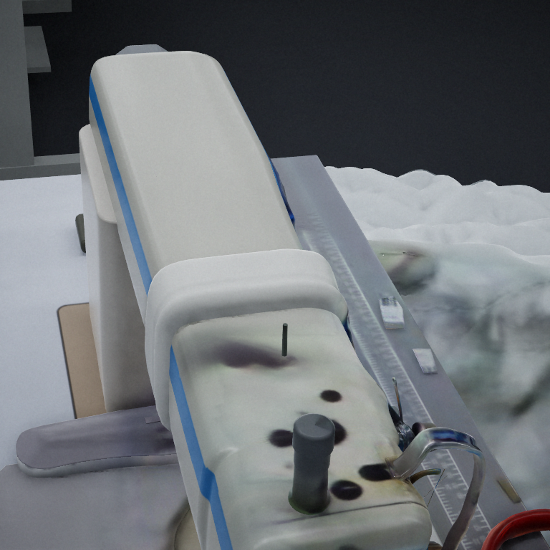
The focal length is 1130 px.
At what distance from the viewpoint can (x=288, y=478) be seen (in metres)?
0.476

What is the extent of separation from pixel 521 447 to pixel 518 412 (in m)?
0.044

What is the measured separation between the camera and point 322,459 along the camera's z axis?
446 millimetres

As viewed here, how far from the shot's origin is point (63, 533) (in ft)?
2.385

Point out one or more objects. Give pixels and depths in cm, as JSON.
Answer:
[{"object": "white tag", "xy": [427, 361], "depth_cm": 89.5}, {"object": "white band", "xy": [238, 276], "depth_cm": 57.6}, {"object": "small white block", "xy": [389, 304], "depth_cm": 95.6}]

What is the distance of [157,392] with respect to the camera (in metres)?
0.579

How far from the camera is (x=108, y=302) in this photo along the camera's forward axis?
76.7cm

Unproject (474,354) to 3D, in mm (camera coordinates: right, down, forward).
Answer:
(203, 81, 1147)

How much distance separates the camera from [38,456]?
0.767m

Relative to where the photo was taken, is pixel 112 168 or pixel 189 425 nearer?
pixel 189 425

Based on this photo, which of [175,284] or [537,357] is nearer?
[175,284]

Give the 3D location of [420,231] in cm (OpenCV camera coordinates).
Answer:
(18.1, -5.4, 140.3)

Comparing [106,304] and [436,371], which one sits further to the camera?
[436,371]

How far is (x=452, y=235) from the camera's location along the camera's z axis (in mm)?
1410

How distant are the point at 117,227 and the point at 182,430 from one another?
0.226m

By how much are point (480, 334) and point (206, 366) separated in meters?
0.654

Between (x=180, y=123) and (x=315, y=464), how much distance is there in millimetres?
347

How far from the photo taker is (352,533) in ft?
1.489
